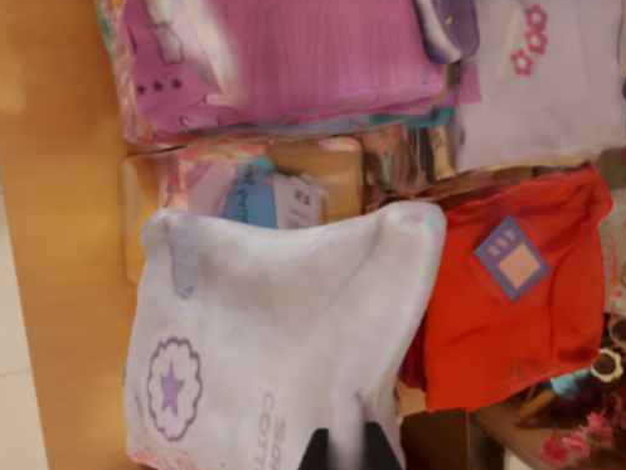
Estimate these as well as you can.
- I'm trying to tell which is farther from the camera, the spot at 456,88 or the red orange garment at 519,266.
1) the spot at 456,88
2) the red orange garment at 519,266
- 2
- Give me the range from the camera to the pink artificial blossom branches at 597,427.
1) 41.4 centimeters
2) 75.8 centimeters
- 2
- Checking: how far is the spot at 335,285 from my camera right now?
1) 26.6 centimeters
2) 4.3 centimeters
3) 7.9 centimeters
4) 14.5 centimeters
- 4
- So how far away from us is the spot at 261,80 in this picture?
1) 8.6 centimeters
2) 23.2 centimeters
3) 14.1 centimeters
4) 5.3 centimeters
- 2
